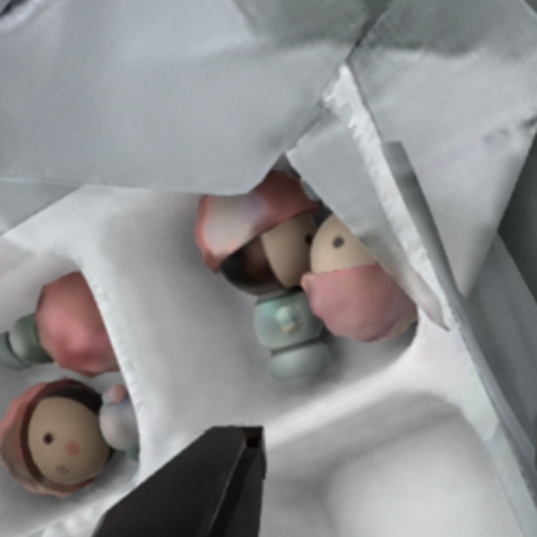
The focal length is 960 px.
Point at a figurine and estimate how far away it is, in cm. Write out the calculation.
Location: (79, 420)
Opposite edges: (43, 382), (89, 482)
Size in pixels = sqrt((89 - 43)^2 + (482 - 382)^2) = 110 px
Physical size: about 1.9 cm
Distance from the camera = focal length * physical size / size in pixels = 960 * 1.9 / 110 = 16.6 cm
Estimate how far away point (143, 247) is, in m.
0.146
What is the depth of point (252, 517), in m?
0.080
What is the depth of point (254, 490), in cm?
8.1
